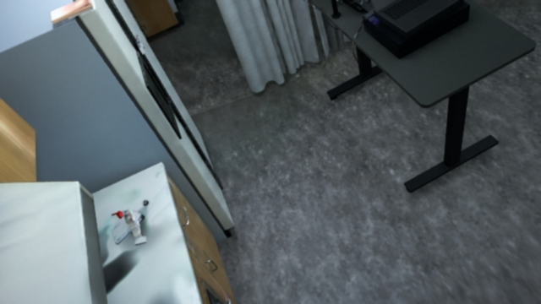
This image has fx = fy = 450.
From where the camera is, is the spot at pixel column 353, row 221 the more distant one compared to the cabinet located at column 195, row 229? Yes
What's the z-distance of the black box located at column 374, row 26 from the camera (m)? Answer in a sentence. It's about 2.23 meters away.
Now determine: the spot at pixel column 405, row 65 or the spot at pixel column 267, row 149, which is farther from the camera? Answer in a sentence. That would be the spot at pixel column 267, row 149.
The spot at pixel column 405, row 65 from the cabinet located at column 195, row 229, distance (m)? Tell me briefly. roughly 1.31 meters
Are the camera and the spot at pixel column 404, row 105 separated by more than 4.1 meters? No
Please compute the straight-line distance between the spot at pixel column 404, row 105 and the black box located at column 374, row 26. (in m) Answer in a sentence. My estimate is 1.06 meters.
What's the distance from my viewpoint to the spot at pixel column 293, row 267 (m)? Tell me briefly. Close to 2.65 meters.
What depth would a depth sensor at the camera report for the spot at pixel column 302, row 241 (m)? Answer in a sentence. I'd estimate 2.73 meters.
